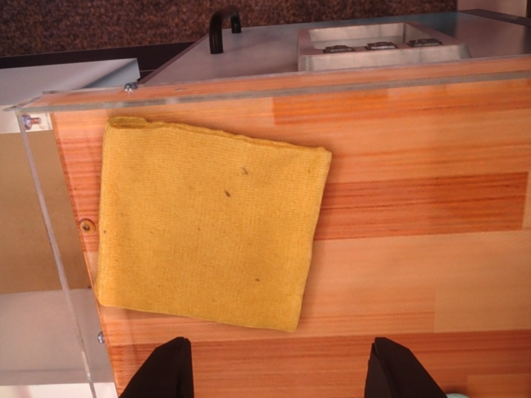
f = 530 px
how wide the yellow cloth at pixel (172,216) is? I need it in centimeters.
10.2 centimeters
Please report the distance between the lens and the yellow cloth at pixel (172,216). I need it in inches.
The depth is 9.8 inches.
